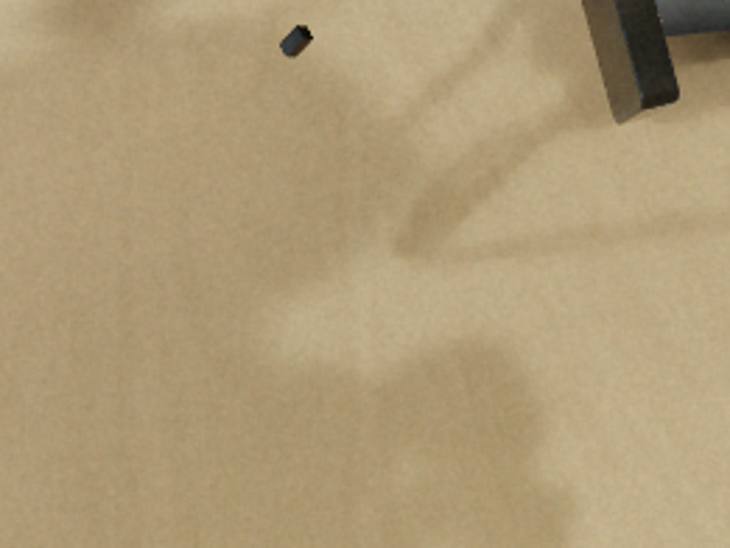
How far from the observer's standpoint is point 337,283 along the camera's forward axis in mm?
328

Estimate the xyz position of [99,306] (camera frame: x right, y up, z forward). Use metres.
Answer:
(-0.075, -0.009, 0.340)

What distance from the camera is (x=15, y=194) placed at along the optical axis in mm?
392

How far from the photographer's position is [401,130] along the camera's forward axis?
1.250 feet

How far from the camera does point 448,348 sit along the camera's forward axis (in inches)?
11.81

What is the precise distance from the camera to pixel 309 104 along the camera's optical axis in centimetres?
40.2

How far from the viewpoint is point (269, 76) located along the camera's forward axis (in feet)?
1.382

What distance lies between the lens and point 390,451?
0.910 feet

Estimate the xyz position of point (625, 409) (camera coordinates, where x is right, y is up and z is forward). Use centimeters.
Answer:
(6.4, -3.4, 27.2)

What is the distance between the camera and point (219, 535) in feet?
0.883

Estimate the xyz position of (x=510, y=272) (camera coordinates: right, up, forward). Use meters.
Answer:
(0.041, 0.000, 0.318)

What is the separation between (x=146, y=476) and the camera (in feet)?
0.943

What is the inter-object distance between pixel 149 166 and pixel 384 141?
78 mm
